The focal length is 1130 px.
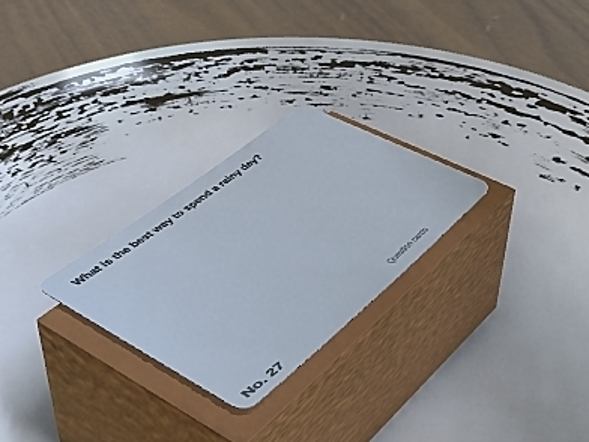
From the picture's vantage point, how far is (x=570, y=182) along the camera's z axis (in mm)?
314

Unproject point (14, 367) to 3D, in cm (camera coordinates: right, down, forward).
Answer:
(-6.5, 3.4, 26.3)

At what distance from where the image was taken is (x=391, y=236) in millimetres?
240

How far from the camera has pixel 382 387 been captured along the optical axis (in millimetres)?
237

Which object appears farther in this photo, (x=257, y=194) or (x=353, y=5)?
(x=353, y=5)

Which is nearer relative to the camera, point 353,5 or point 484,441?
point 484,441

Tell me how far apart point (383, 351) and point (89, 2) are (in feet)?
0.760

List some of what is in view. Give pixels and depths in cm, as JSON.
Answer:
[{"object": "orange brick", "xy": [382, 351], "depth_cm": 22.9}, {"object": "white card", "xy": [347, 190], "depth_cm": 25.3}]

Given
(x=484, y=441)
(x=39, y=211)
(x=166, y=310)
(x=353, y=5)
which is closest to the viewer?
(x=166, y=310)

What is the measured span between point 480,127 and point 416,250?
106 mm

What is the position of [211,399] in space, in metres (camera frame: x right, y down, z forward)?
(-0.015, 0.032, 0.204)

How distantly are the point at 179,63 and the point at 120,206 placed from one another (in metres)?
0.058

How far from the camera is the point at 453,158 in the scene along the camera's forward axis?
32.7 cm

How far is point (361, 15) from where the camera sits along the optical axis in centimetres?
40.7

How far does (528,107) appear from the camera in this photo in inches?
13.12

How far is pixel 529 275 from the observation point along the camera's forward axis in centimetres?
28.9

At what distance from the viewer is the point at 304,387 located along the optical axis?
207mm

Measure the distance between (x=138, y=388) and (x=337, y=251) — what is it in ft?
0.173
